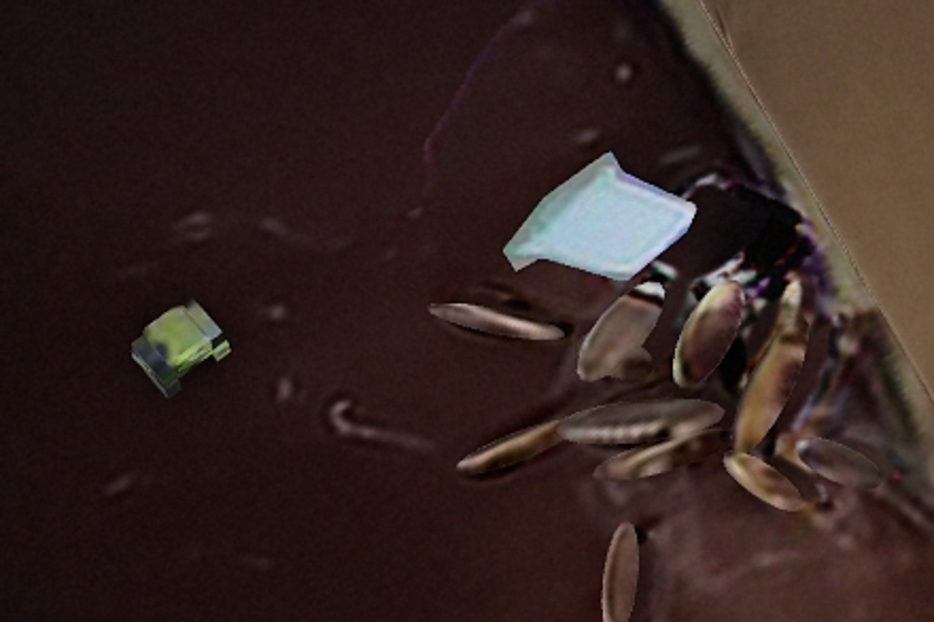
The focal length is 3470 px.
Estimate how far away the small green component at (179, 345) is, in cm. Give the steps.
True size ≈ 1.5 cm
Edges: (144, 372), (213, 320)
Size in the image = sqrt((213 - 144)^2 + (372 - 320)^2) = 86 px
Distance from the camera = focal length * true size / size in the image = 3470 * 1.5 / 86 = 60.5 cm
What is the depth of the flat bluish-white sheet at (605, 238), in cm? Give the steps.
True size ≈ 2.2 cm
Edges: (561, 185), (634, 273)
Size in the image = sqrt((634 - 561)^2 + (273 - 185)^2) = 114 px
Distance from the camera = focal length * true size / size in the image = 3470 * 2.2 / 114 = 67.0 cm
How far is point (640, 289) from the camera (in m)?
0.615
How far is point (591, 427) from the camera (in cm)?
60.2
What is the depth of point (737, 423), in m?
0.606
